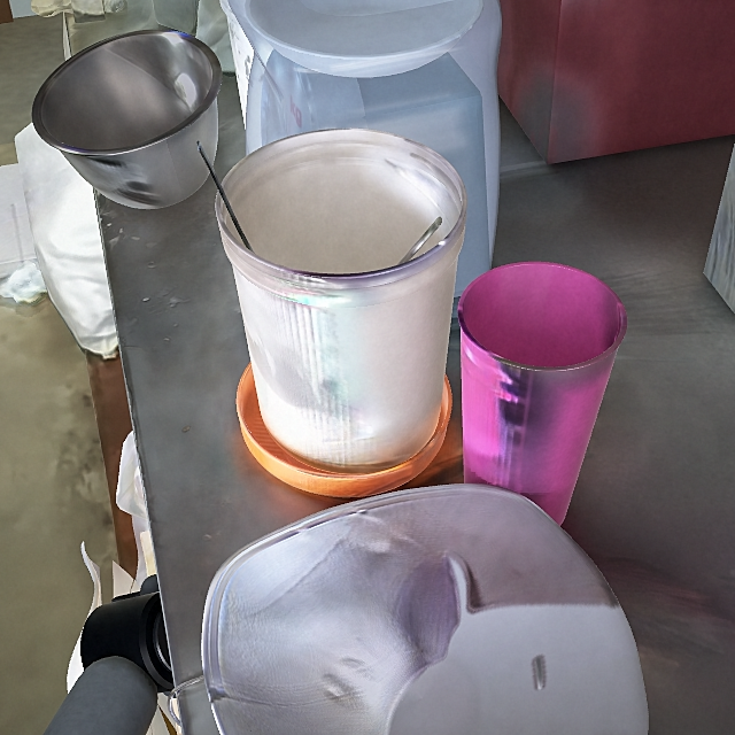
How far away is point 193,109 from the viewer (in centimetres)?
98.8

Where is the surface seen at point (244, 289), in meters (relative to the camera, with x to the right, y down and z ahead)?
(-0.067, -0.042, 0.665)

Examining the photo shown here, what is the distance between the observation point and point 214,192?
0.959 m

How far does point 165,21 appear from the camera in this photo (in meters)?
1.163

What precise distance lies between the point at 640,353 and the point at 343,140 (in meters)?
0.247

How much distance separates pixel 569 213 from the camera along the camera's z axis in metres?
0.928

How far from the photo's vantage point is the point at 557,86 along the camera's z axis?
3.045ft

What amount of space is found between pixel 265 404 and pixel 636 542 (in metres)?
0.228

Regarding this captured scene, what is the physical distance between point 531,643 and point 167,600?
0.200 metres

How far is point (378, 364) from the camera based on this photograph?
66.0 centimetres

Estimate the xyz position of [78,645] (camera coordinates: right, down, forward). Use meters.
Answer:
(-0.245, 0.237, 1.040)

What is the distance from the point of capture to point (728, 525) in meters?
0.698

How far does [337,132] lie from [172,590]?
0.911ft

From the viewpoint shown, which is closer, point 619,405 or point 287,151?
point 287,151

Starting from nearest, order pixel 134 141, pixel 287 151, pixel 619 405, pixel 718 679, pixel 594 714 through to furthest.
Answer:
pixel 594 714 → pixel 718 679 → pixel 287 151 → pixel 619 405 → pixel 134 141

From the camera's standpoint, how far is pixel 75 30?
3.869 feet

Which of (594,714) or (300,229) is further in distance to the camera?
(300,229)
